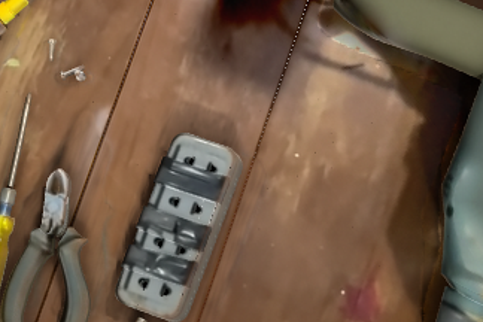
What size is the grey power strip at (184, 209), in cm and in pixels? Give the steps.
Real size ~ 12.5 cm
Edge pixels: (146, 312), (210, 141)
Size in the image = sqrt((210 - 146)**2 + (312 - 141)**2) = 183 px
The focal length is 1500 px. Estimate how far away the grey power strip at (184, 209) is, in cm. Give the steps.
Distance = focal length * real size / size in the image = 1500 * 12.5 / 183 = 102.5 cm
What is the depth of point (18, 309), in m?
1.05
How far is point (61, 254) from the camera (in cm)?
104.9
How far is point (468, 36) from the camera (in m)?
1.01
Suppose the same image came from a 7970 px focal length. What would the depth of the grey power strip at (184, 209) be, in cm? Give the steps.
Distance = focal length * real size / size in the image = 7970 * 12.5 / 183 = 544.4 cm
